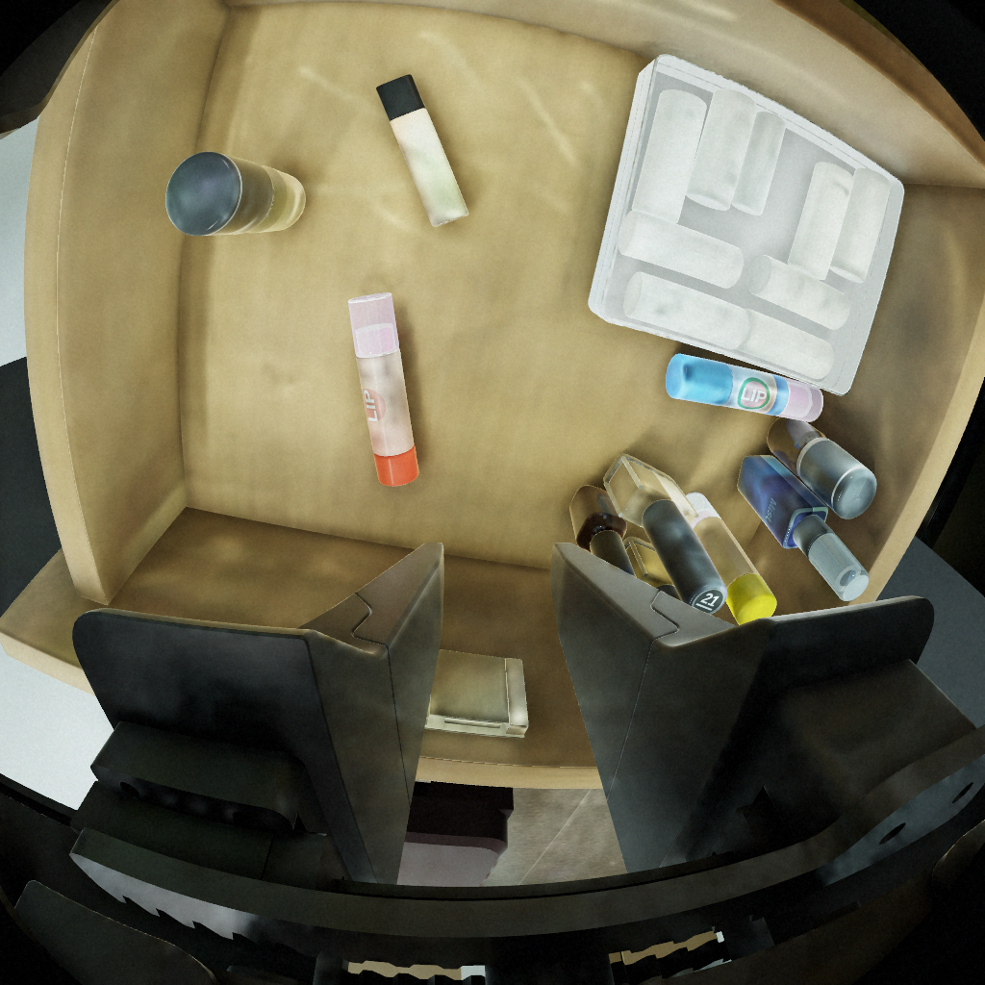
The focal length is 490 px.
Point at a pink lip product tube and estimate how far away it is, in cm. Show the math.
Pixel: (384, 408)
Edges: (367, 422), (409, 415)
Size in pixels = √((409 - 367)² + (422 - 415)²) = 43 px
True size ≈ 1.6 cm
Distance = focal length · true size / size in pixels = 490 · 1.6 / 43 = 18.2 cm
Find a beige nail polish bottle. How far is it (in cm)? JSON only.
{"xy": [638, 489], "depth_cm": 17.9}
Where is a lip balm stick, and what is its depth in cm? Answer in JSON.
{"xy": [714, 388], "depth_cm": 17.1}
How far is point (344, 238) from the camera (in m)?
0.156
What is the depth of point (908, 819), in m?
0.024
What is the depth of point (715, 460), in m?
0.206
